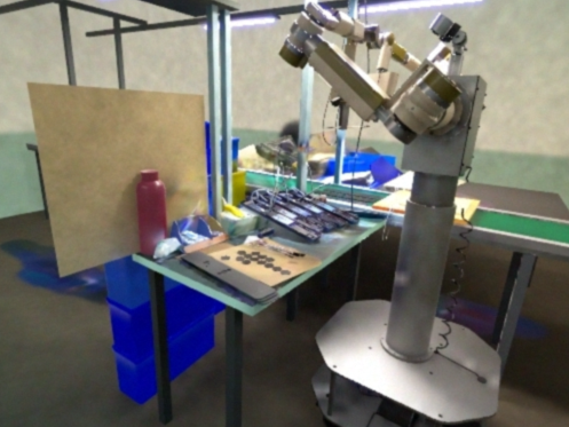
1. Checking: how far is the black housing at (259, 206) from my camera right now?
1.49 metres
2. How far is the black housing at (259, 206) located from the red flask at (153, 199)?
0.50 metres
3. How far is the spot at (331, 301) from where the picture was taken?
2.33 metres
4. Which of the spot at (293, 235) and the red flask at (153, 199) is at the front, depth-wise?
The red flask at (153, 199)
